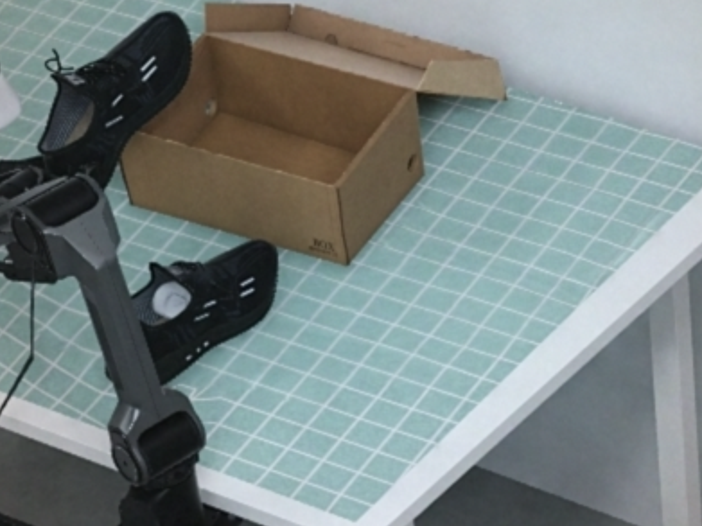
If you stretched a string from the black shoe seen at (81, 122) straight to the brown cardboard shoe box seen at (329, 108), how long would it be? Round it. -> About 0.3 metres.
How far would I have to move to get from pixel (336, 291) to pixel (105, 252) in a straight line? Round it. -> About 0.5 metres.
What is the Euclidean distance between pixel (245, 271) and pixel (428, 0)? Round it. -> About 0.5 metres.
Need depth of pixel (336, 291) from the camera. Round it. -> About 4.4 metres.
Find the depth of the brown cardboard shoe box seen at (329, 108). Round it. -> About 4.6 metres.
If I'm looking through this camera, how far away is the black shoe seen at (81, 122)? Round it. -> About 4.5 metres.
More than 5.5 metres between the camera and pixel (245, 271)? -> No.
